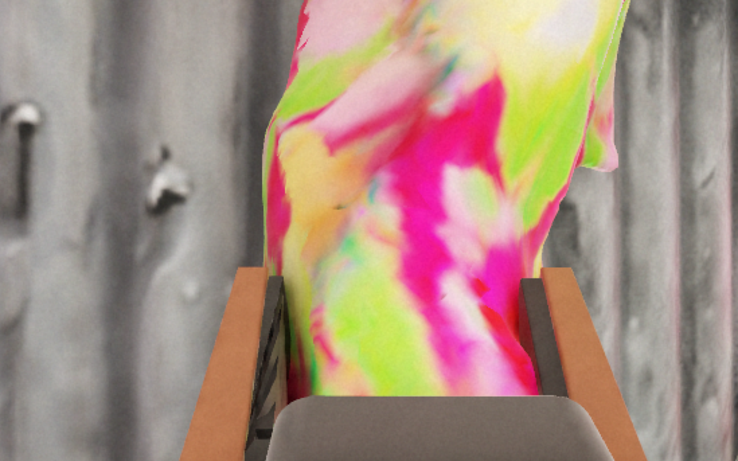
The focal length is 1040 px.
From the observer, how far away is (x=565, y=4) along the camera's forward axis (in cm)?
15.3

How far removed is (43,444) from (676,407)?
7.13 inches

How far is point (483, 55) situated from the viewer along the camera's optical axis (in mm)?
146

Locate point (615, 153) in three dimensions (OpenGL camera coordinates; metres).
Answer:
(0.054, 0.017, -0.227)

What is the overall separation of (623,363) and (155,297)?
0.139 meters

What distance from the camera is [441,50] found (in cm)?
14.9

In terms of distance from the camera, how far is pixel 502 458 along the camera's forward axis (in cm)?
6.7

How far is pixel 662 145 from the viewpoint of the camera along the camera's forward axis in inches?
10.94

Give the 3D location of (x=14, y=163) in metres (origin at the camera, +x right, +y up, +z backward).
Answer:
(-0.058, 0.011, -0.170)

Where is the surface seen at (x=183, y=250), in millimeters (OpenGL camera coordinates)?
(-33, -3, -186)

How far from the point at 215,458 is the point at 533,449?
2.25 inches

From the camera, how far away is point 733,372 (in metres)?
0.318

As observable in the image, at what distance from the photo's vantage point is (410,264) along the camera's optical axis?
137mm

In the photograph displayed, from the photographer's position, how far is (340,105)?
15.7 centimetres

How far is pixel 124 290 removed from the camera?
17.9 centimetres
